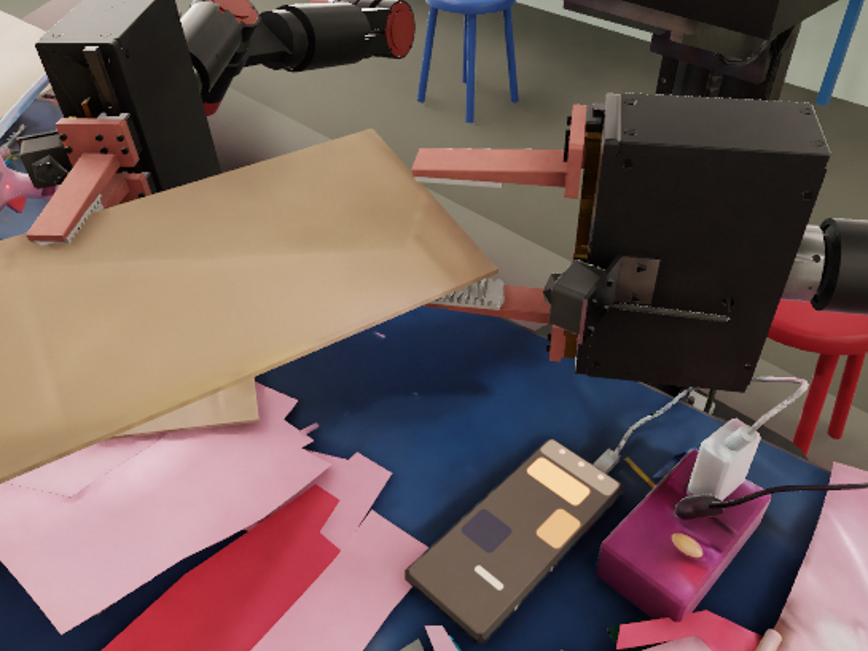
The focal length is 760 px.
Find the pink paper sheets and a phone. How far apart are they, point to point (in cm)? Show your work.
Pink paper sheets: pixel (195, 500), depth ~ 51.4 cm
Phone: pixel (451, 580), depth ~ 49.2 cm
Difference in the image plane ~ 18.0 cm
Depth difference = 51.4 - 49.2 = 2.2 cm
Total distance = sqrt(difference in the image plane**2 + depth difference**2) = sqrt(18.0**2 + 2.2**2) = 18.1 cm
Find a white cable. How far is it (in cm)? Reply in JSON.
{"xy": [741, 436], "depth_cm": 46.5}
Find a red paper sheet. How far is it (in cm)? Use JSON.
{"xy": [263, 575], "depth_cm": 50.0}
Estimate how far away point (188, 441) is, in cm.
56.4
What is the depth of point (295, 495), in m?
0.55
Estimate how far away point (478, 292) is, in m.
0.40
